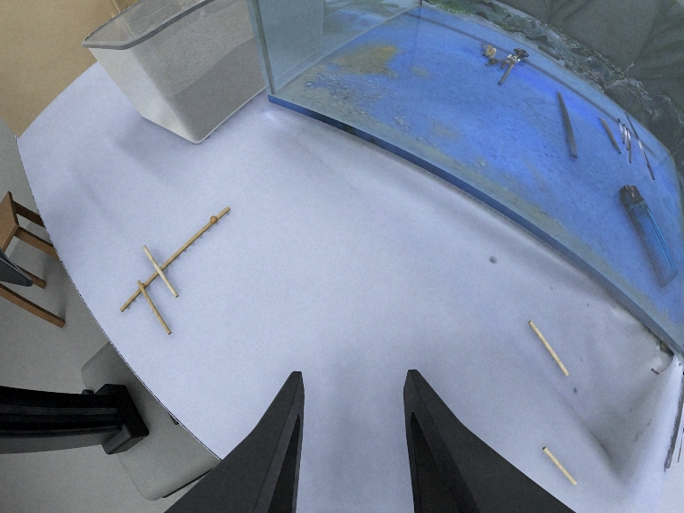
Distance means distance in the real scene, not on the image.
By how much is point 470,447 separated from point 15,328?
1963 millimetres

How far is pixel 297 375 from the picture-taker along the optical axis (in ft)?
0.304

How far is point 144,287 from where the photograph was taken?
14.9 cm

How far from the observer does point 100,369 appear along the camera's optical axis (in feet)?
2.058

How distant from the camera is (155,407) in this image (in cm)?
59.6

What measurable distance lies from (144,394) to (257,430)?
2.649 ft

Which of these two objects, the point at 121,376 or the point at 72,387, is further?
the point at 72,387

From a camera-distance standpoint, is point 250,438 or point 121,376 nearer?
point 250,438

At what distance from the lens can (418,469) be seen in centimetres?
7.7

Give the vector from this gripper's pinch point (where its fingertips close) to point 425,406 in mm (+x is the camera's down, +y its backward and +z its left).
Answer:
(-3, 27, -19)

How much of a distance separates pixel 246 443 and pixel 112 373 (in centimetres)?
89.6

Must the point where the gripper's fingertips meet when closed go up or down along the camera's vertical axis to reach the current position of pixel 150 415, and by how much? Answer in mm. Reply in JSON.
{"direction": "down", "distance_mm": 371}

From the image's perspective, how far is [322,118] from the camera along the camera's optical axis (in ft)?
0.630

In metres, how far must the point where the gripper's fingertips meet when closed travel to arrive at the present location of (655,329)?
0.229

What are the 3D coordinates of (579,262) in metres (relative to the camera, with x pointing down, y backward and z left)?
(0.004, -0.147, -0.151)

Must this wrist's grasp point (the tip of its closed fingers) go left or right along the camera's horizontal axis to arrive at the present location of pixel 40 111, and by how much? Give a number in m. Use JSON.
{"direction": "left", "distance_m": 0.510}

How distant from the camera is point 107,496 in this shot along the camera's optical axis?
606 mm

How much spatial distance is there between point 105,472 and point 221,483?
1.305 metres

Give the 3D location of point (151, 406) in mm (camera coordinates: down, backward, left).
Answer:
(392, -596, 497)

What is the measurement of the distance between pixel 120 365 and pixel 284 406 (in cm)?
86.7

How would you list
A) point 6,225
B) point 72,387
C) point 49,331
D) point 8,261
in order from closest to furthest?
point 8,261, point 6,225, point 72,387, point 49,331

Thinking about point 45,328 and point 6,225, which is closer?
point 6,225

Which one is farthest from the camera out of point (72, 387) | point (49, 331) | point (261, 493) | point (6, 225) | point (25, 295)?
point (25, 295)

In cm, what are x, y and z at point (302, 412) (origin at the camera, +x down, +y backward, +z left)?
(5.5, -9.4, 1.4)

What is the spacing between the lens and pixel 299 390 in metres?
0.091

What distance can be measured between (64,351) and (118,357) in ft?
1.929

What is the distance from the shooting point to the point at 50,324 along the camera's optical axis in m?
0.867
